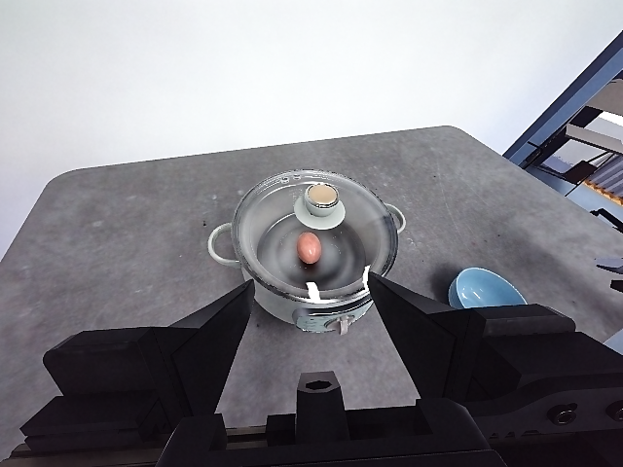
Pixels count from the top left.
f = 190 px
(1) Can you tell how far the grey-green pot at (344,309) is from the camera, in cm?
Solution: 23 centimetres
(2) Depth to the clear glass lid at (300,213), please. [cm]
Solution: 25 centimetres
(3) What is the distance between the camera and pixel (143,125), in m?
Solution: 0.48 metres
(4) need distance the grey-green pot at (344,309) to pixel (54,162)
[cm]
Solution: 76 centimetres
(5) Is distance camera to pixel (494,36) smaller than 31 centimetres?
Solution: no
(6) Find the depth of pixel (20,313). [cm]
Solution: 30 centimetres
